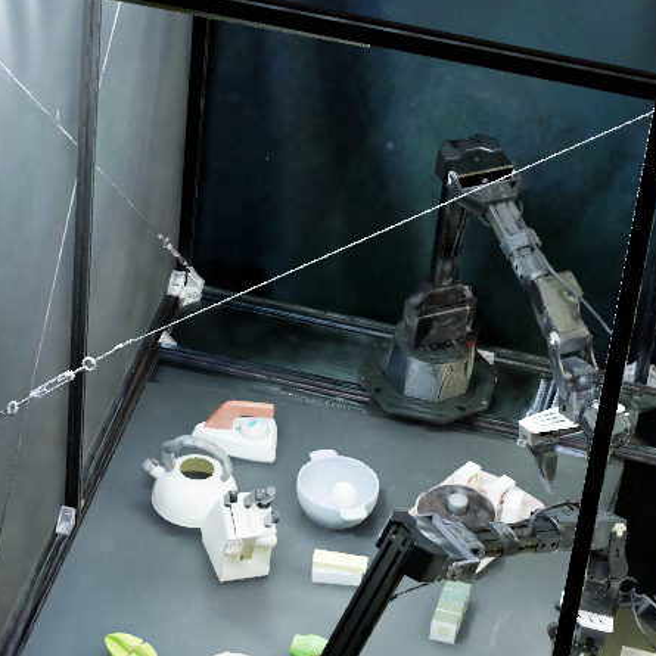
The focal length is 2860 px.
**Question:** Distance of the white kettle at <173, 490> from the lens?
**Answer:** 4.11 metres.

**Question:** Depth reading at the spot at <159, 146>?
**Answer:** 4.25 metres.

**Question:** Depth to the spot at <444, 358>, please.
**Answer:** 4.31 metres.

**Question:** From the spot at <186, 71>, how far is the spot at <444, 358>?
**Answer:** 0.58 metres.

